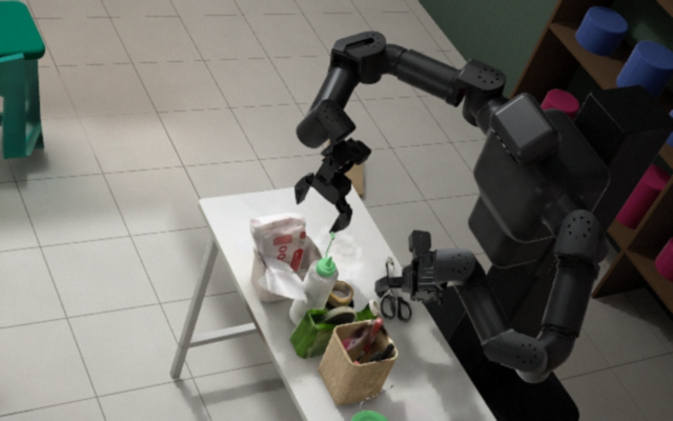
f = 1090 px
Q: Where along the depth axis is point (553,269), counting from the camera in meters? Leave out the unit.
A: 2.87
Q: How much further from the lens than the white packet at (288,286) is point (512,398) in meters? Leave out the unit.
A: 0.67
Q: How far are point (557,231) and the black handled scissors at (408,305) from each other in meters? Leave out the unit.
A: 0.50
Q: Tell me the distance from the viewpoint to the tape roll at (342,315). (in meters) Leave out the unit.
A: 2.58
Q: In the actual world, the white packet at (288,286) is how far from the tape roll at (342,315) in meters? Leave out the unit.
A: 0.15
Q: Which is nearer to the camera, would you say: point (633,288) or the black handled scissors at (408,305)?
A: black handled scissors at (408,305)
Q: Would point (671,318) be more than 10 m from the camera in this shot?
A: No
